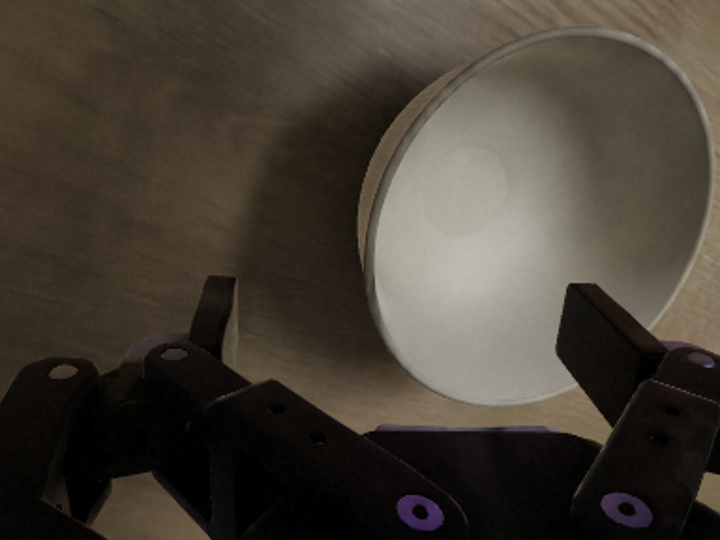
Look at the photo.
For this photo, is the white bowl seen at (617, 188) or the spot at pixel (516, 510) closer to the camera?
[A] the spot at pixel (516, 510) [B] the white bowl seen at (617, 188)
A
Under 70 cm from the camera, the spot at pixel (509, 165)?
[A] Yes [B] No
A
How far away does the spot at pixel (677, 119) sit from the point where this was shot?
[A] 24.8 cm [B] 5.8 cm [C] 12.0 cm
A
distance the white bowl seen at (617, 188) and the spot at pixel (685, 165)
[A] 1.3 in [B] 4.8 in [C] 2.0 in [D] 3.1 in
A
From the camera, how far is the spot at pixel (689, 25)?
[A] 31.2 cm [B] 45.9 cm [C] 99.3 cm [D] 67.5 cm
A
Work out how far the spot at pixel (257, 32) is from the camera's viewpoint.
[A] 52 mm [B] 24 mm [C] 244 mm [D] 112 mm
C
